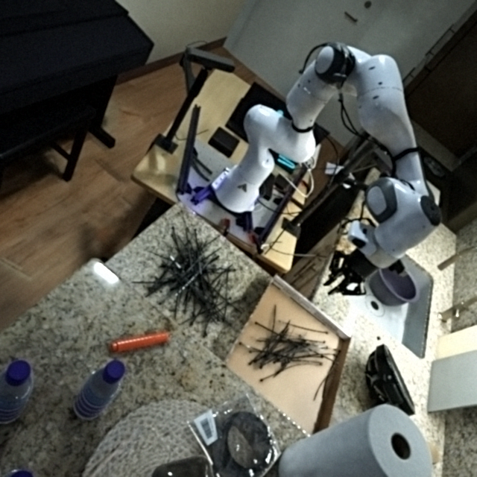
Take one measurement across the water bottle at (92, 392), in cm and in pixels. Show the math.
True size ≈ 5.5 cm
Edge pixels: (83, 385), (108, 404)
Apparent size = √((108 − 83)² + (404 − 385)²) = 31 px
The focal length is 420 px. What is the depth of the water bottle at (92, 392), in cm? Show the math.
Distance = focal length × true size / apparent size = 420 × 5.5 / 31 = 74.5 cm
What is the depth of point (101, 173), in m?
2.495
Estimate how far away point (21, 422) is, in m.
0.726
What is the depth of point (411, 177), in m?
1.035
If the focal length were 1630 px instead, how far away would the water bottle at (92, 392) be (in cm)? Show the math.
Distance = focal length × true size / apparent size = 1630 × 5.5 / 31 = 289.2 cm
